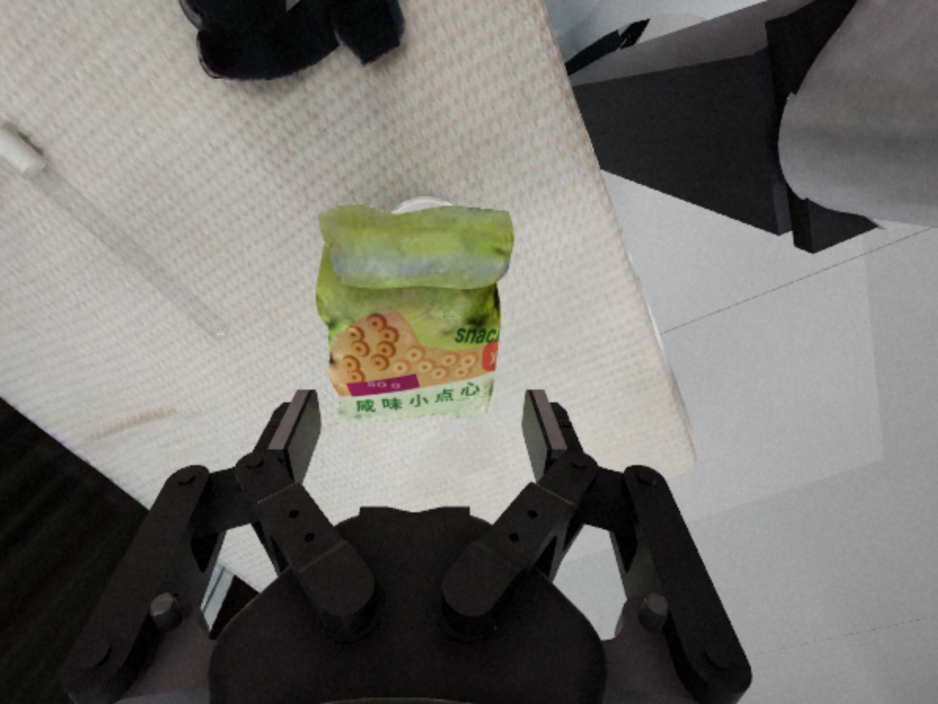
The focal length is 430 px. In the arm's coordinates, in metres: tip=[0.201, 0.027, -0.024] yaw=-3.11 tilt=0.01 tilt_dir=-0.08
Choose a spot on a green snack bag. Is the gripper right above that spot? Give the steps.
Green snack bag: pixel (399, 363)
Spot straight below the gripper: (424, 358)
Gap right in the picture ≈ -0.013 m
Gap up in the picture ≈ -0.003 m
Picture right, in the arm's axes = (cos(yaw), sin(yaw)) = (cos(-3.11), sin(-3.11)) = (-1.000, -0.032)
Picture up, in the arm's axes = (-sin(yaw), cos(yaw)) = (0.032, -1.000)
Move = gap right × picture right + gap up × picture up = -0.013 × (-1.000, -0.032) + (-0.003) × (0.032, -1.000) = (0.013, 0.003) m
New position = tip + move = (0.201, 0.027) + (0.013, 0.003) = (0.214, 0.030) m
Distance to move = √(0.013² + 0.003²) = 0.013 m
Lined up (within 0.02 m)? 0.013 < 0.02, so yes
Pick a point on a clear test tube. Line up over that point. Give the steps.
Clear test tube: pixel (40, 178)
Spot straight below the gripper: (424, 358)
Gap right in the picture ≈ -0.288 m
Gap up in the picture ≈ 0.063 m
Picture right, in the arm's axes = (cos(yaw), sin(yaw)) = (cos(-3.11), sin(-3.11)) = (-1.000, -0.032)
Picture up, in the arm's axes = (-sin(yaw), cos(yaw)) = (0.032, -1.000)
Move = gap right × picture right + gap up × picture up = -0.288 × (-1.000, -0.032) + 0.063 × (0.032, -1.000) = (0.290, -0.054) m
New position = tip + move = (0.201, 0.027) + (0.290, -0.054) = (0.491, -0.027) m
Distance to move = √(0.290² + (-0.054)²) = 0.295 m
Lined up before moving (within 0.02 m)? 0.295 ≥ 0.02, so no
